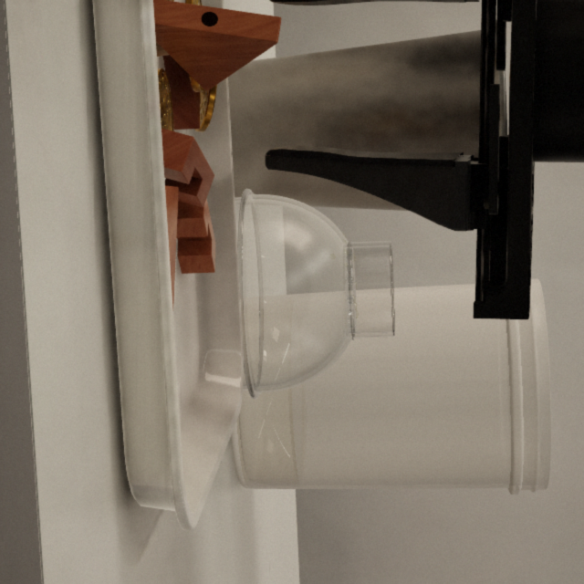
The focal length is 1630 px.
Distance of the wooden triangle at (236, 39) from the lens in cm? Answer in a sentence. I'd estimate 49.9 centimeters.
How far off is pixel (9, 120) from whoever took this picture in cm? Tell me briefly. About 35.0 centimeters.
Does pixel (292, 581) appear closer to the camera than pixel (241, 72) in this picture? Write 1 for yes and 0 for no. 0
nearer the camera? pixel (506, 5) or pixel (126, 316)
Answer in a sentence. Pixel (126, 316) is closer.
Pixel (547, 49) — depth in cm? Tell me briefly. About 53.0 centimeters.
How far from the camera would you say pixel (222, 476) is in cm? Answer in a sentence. It's roughly 69.2 centimeters from the lens.
